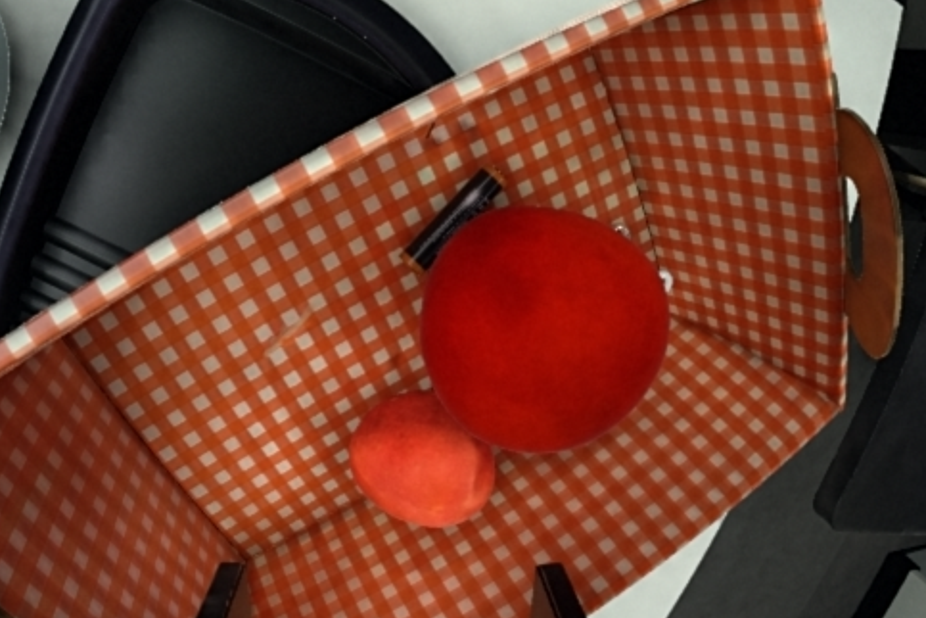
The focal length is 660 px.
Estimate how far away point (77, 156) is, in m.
0.24
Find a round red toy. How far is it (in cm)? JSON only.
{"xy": [438, 465], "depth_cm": 20.9}
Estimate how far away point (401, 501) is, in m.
0.22
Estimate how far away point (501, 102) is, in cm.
22.1
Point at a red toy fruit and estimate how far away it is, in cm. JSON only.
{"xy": [555, 377], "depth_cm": 16.7}
